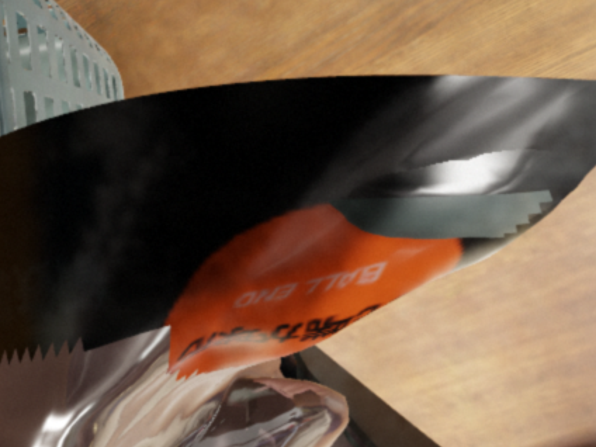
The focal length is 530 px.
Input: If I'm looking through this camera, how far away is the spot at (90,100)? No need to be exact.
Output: 30cm.
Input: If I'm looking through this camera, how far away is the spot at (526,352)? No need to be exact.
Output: 45cm.
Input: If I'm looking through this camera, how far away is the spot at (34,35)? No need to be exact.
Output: 22cm.
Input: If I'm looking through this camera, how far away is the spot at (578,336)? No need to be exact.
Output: 45cm.
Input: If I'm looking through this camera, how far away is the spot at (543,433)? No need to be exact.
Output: 46cm.
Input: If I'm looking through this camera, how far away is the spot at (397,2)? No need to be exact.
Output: 41cm.
